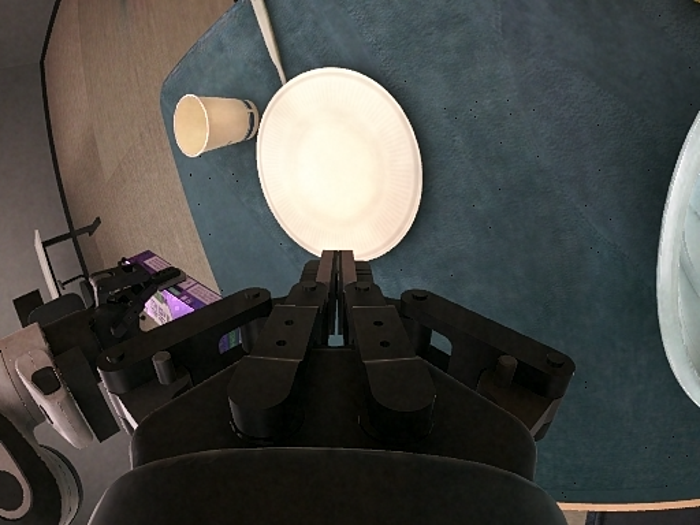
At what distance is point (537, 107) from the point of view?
236 millimetres

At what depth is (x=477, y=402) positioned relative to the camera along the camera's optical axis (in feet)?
0.225

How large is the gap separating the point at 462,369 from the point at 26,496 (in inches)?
12.37

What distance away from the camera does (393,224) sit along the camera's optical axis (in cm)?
33.8

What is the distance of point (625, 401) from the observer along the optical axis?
258 millimetres

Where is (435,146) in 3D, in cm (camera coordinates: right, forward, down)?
(7.6, 29.8, -10.2)

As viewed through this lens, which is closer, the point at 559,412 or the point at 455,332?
the point at 455,332

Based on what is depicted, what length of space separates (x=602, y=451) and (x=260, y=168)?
1.688 ft

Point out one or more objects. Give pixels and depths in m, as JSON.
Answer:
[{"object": "white paper cup", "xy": [196, 125], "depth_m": 0.391}, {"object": "white plate", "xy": [349, 183], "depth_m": 0.357}, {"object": "white toothbrush", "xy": [270, 34], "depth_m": 0.342}]

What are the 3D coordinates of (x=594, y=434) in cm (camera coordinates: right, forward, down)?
(25.9, 28.6, 18.2)

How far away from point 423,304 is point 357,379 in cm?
4.0

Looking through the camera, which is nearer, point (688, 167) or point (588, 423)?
point (688, 167)

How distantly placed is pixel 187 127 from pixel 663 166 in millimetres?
486

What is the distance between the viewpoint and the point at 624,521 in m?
0.335

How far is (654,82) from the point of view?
0.173 meters

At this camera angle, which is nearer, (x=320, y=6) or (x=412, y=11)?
(x=412, y=11)

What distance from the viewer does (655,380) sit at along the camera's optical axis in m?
0.235

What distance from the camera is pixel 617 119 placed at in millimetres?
202
